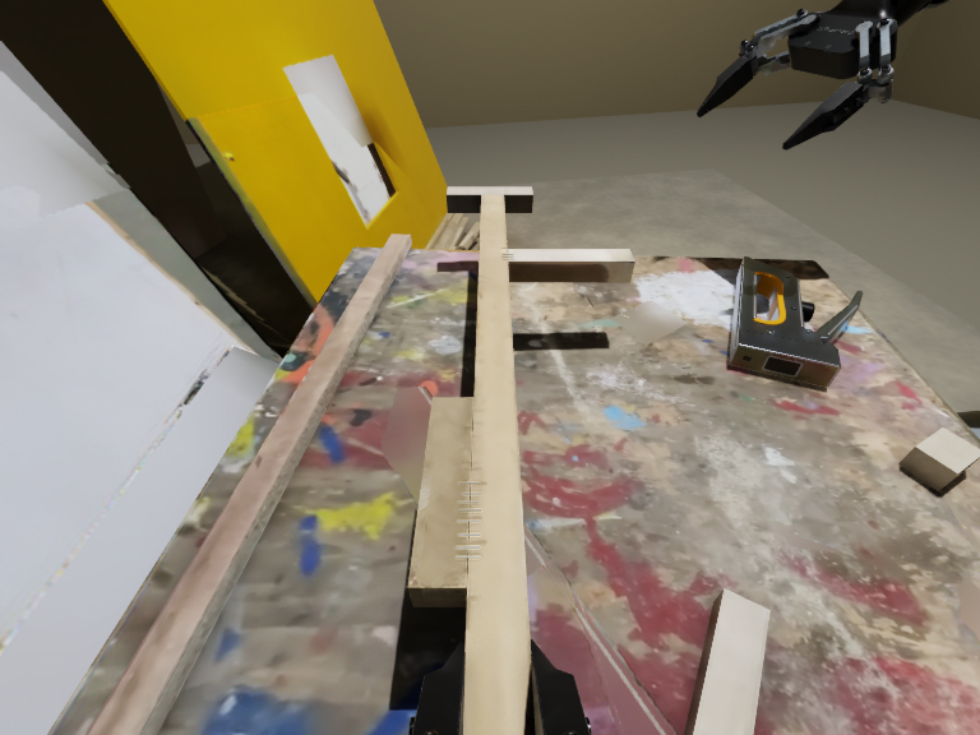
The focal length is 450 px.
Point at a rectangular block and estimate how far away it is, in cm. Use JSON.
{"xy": [722, 660], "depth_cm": 21.7}
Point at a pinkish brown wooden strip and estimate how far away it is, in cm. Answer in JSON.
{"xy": [120, 716], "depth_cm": 21.2}
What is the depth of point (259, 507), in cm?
29.2
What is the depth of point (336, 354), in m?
0.403
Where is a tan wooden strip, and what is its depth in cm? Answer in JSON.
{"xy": [488, 517], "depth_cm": 20.4}
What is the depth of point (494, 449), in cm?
23.2
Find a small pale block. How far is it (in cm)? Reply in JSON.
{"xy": [944, 457], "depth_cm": 29.6}
